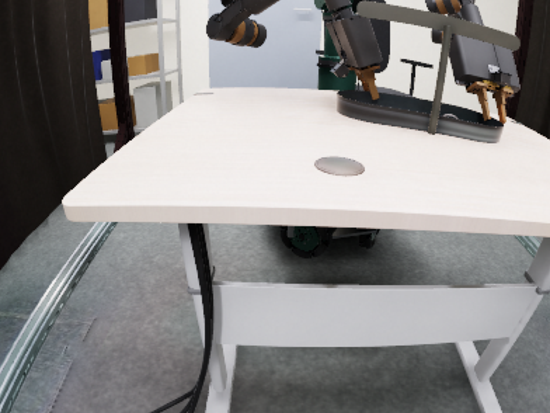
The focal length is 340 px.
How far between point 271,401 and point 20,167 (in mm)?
1423

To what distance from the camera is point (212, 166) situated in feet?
1.057

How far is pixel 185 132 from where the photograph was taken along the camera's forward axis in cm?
43.1

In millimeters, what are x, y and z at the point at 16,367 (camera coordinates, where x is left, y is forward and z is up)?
(721, 670, -414)

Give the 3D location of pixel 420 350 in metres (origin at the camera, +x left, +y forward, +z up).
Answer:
(-0.417, 0.848, -0.404)

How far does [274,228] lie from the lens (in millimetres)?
1421

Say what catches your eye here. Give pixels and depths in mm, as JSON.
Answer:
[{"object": "cable grommet", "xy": [344, 170], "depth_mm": 312}, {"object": "black oval tray", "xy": [392, 111], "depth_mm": 476}]

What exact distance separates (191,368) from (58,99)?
1.514m

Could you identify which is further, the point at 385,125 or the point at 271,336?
the point at 271,336

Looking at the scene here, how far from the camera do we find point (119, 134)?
152.0 centimetres

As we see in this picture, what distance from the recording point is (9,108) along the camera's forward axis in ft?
3.717

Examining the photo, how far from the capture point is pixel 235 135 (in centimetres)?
41.5

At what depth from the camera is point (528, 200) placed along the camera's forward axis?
28.6 centimetres

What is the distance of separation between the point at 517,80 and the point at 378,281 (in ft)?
2.643

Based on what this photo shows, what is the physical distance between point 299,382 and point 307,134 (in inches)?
24.96

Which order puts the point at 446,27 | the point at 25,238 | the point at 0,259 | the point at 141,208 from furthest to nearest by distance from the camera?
the point at 25,238
the point at 0,259
the point at 446,27
the point at 141,208

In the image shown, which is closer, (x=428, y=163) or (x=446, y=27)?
(x=428, y=163)

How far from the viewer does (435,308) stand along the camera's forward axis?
570mm
